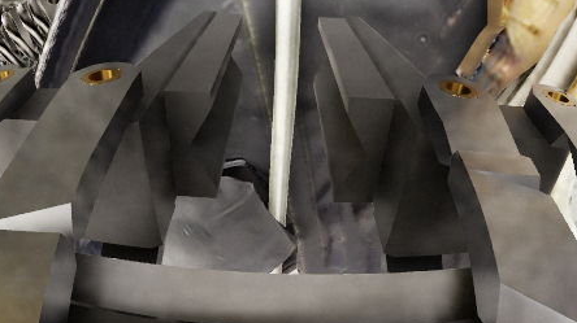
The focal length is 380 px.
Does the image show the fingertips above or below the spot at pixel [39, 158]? In the image, the fingertips are above the spot at pixel [39, 158].
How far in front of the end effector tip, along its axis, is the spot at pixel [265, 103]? Roughly 2.8 centimeters.
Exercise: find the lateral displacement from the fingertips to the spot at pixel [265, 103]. Just about 0.5 centimeters left.
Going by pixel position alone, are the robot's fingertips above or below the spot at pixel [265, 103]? The robot's fingertips appear above the spot at pixel [265, 103] in the image.
